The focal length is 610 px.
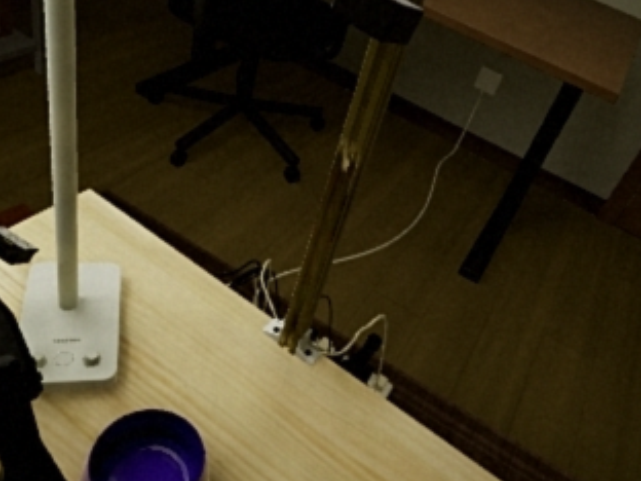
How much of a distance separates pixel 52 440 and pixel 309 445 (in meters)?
0.204

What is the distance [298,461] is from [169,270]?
241 millimetres

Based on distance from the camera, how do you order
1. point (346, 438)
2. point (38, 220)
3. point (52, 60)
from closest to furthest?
point (52, 60)
point (346, 438)
point (38, 220)

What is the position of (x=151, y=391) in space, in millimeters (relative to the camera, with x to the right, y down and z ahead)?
(-145, 128, 539)

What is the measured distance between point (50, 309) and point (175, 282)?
4.72 inches

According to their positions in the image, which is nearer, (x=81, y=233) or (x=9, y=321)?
(x=9, y=321)

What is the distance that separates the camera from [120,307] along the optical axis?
23.45 inches

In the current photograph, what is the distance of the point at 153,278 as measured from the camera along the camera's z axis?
630 mm

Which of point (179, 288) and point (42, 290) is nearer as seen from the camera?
point (42, 290)

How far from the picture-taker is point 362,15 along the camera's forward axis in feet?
1.108

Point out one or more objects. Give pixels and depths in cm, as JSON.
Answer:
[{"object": "purple bowl", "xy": [153, 453], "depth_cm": 49.8}]

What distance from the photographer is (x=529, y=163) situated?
1.875 metres

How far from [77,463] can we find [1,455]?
0.720 ft

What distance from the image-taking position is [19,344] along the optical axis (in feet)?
1.048

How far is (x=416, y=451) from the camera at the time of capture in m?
0.554

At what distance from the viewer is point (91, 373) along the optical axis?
1.718 feet

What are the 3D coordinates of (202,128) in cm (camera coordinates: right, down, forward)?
(-37.3, -36.2, 193.7)

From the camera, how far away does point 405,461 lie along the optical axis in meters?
0.545
